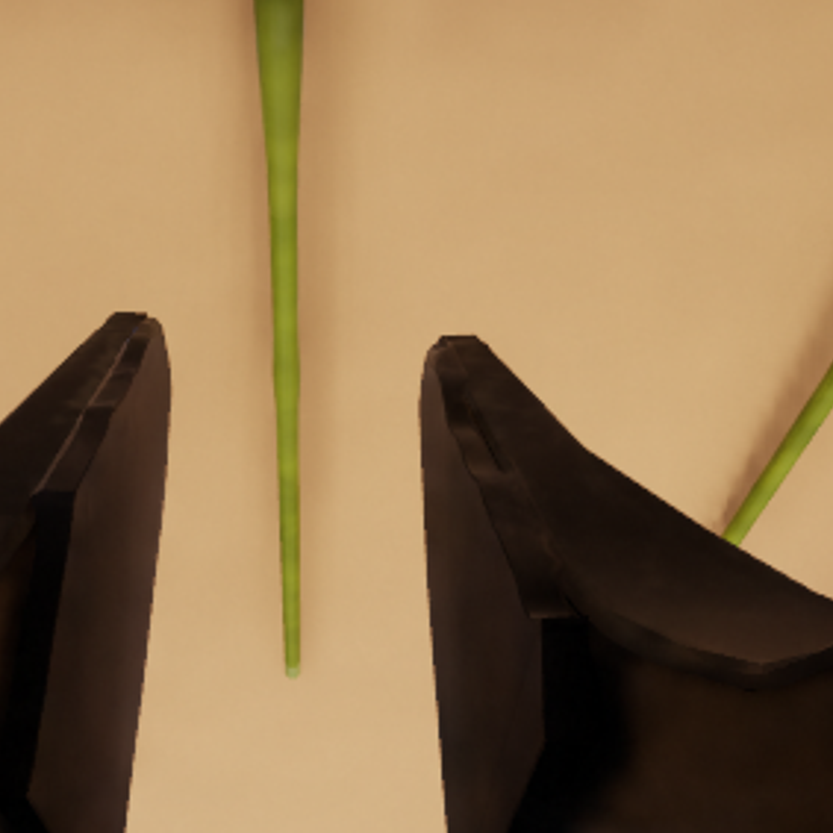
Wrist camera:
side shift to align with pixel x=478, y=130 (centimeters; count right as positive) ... 2.4
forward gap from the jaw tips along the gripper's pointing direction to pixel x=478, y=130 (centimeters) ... 4.9
